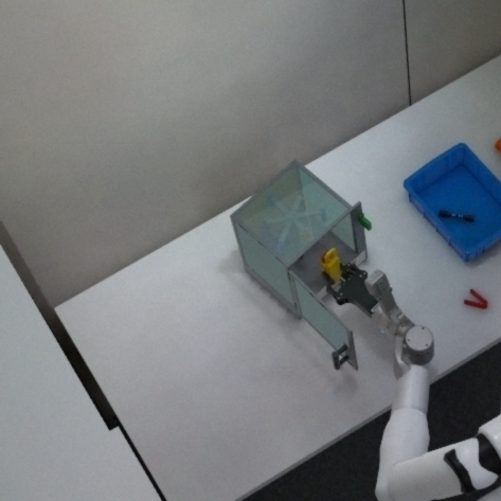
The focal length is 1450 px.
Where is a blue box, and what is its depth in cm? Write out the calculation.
Position in the image: (446, 174)
Endpoints: (434, 228), (493, 174)
Size in pixels = sqrt((493 - 434)^2 + (228 - 174)^2) = 80 px
True size ≈ 18.1 cm
Depth = focal length * true size / size in pixels = 1450 * 18.1 / 80 = 328.1 cm
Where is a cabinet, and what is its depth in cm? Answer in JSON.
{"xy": [311, 226], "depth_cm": 304.3}
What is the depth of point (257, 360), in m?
3.19
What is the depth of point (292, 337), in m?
3.21
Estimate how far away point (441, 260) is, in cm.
327.0
